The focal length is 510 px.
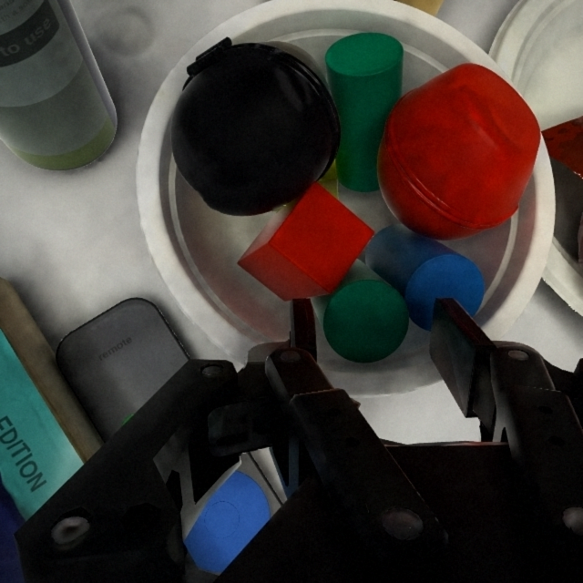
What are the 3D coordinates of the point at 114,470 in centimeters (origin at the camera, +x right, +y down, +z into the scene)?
(-2.9, 3.0, 8.5)

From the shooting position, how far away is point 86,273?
0.23m

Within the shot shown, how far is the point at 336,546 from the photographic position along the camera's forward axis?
75 millimetres

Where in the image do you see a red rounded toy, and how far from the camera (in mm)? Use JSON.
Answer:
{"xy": [453, 140], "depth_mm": 168}

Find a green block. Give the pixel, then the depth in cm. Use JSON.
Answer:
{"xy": [363, 311], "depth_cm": 17.3}

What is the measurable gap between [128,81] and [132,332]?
0.12 meters

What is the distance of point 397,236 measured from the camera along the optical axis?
0.21 metres

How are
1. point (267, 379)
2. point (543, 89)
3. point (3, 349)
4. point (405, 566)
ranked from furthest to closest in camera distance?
point (543, 89) → point (3, 349) → point (267, 379) → point (405, 566)

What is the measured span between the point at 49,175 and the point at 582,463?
0.764 ft

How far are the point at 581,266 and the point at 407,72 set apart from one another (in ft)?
0.40

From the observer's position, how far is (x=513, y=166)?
0.17m

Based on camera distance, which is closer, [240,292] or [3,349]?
[3,349]

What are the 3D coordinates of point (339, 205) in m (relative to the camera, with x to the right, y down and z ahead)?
(0.017, -0.030, 0.178)

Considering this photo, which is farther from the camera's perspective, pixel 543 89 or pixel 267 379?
pixel 543 89

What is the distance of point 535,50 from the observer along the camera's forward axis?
0.858 ft

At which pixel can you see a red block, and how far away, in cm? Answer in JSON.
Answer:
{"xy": [319, 251], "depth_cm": 17.5}

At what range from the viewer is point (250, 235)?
0.774ft

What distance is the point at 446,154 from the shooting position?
17.1 cm

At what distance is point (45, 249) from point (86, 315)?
3.6 centimetres

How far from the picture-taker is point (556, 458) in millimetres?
82
